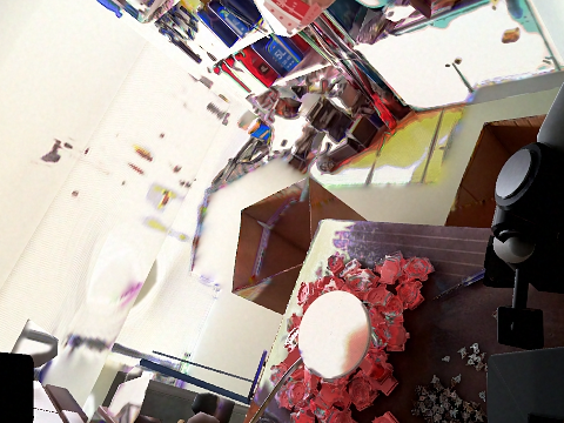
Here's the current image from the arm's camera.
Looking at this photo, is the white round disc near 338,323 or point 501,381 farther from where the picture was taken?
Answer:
white round disc near 338,323
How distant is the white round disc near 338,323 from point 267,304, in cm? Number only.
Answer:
102.3
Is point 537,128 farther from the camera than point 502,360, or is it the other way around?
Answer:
point 537,128
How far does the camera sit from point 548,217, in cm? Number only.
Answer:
35.6
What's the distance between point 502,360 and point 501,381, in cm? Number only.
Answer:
0.4
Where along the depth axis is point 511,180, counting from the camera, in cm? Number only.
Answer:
36.8
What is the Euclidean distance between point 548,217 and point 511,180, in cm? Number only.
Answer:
4.2
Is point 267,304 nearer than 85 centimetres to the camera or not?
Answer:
no
